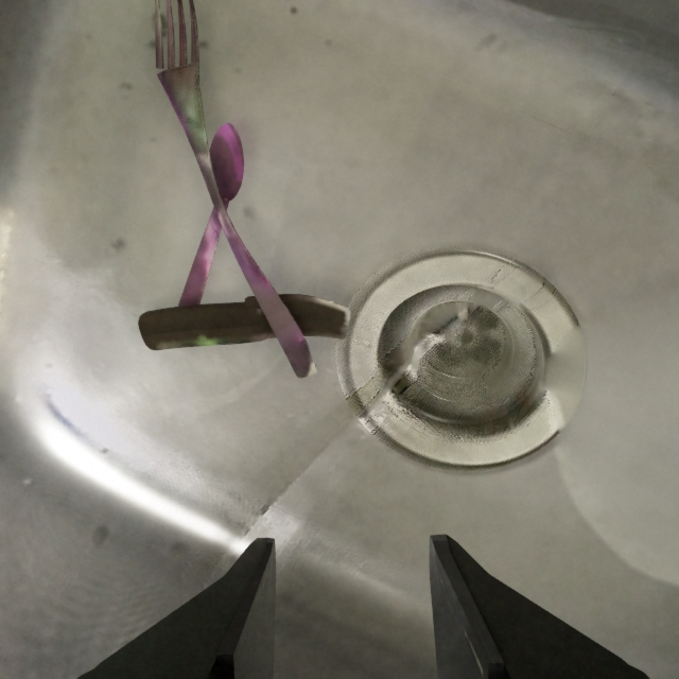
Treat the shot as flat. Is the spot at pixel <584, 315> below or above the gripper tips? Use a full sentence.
The spot at pixel <584, 315> appears above the gripper tips in the shot.
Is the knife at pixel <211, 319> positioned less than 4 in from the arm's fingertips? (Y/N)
N
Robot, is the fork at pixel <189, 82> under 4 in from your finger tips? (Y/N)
N
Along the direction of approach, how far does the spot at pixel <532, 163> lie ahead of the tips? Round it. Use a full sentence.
In the gripper's forward direction, the gap from the tips to the spot at pixel <532, 163> measures 6 in.
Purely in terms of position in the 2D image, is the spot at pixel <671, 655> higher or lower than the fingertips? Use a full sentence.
In the 2D image, the spot at pixel <671, 655> appears lower than the fingertips.
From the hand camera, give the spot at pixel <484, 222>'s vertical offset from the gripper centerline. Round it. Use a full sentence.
Viewed through the wrist-mounted camera, the spot at pixel <484, 222> is displaced vertically from the gripper's boresight by 4 in up.
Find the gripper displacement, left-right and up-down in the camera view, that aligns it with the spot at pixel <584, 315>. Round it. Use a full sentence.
To point right at the spot at pixel <584, 315>, I need to shift 4 in right and 2 in up.
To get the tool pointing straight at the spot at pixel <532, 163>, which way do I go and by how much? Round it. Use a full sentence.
Centering the claw on the spot at pixel <532, 163> means moving it 3 in right and 5 in up.
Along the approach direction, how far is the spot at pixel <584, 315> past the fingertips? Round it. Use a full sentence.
The along-axis distance from the fingertips to the spot at pixel <584, 315> works out to 7 in.
